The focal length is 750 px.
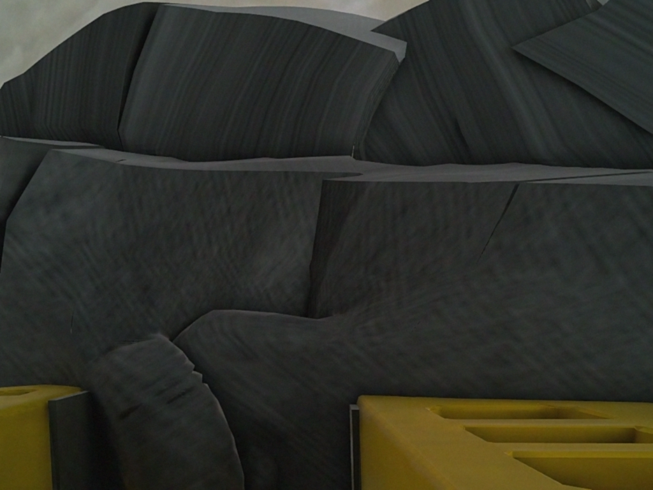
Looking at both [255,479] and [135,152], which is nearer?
[255,479]

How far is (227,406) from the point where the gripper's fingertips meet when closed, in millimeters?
13

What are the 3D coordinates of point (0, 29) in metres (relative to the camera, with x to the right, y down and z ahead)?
(-0.133, -0.088, 0.306)

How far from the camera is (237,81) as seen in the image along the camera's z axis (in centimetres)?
9.7

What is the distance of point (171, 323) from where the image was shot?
0.247 feet

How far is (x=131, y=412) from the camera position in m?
0.065

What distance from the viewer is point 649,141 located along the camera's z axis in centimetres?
7.9

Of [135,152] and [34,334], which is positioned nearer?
[34,334]

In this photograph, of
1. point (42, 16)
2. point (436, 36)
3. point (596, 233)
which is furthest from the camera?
point (42, 16)

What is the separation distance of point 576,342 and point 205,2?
261 millimetres

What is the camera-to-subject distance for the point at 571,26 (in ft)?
0.269

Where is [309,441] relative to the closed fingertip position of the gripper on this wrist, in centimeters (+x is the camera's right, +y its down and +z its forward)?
(0.9, -0.3, -1.2)

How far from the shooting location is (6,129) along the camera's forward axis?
13.1 cm

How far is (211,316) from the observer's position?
7.3 cm

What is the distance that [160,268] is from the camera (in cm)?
7.6

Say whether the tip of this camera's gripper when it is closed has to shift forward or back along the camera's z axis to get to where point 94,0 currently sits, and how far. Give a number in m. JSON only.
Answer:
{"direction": "forward", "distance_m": 0.219}

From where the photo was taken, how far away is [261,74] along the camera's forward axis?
96 mm

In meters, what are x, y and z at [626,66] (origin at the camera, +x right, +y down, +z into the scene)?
(0.032, -0.019, 0.080)

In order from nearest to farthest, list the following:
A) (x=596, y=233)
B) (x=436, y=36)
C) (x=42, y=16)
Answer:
(x=596, y=233)
(x=436, y=36)
(x=42, y=16)

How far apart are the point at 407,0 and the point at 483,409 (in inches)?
9.45

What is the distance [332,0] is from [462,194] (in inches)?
8.99

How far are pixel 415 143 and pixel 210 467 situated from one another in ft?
0.157

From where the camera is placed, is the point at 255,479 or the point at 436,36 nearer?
the point at 255,479

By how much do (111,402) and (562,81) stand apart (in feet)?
0.190

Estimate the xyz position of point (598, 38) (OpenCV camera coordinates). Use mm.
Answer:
(29, -22, 81)

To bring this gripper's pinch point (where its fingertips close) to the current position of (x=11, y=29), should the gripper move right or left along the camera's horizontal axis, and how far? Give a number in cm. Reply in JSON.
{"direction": "left", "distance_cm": 11.8}

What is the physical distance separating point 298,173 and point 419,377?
2.7cm
